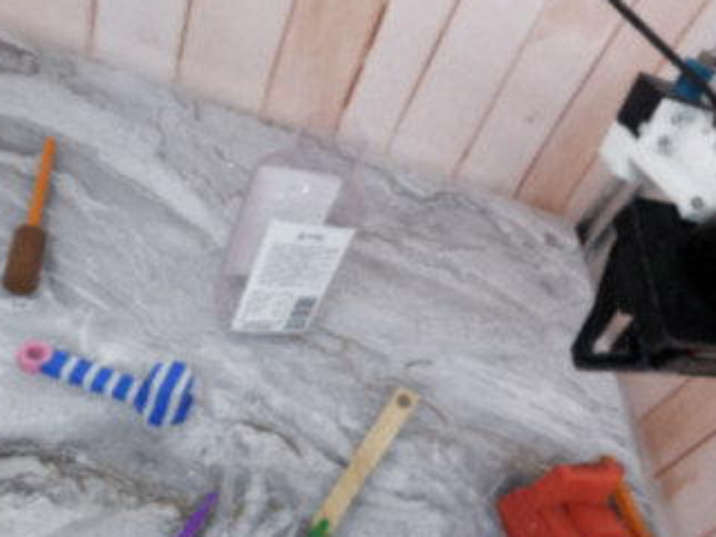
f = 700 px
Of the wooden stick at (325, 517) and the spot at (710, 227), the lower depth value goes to the spot at (710, 227).
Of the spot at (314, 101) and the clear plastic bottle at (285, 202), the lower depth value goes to the clear plastic bottle at (285, 202).
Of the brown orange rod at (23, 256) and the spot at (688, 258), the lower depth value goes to the spot at (688, 258).
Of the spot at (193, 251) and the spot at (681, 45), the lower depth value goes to the spot at (193, 251).
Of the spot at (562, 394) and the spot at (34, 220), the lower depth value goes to the spot at (34, 220).
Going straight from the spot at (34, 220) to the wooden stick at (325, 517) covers 0.240 metres.
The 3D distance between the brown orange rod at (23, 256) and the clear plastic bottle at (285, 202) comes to 0.150 metres.
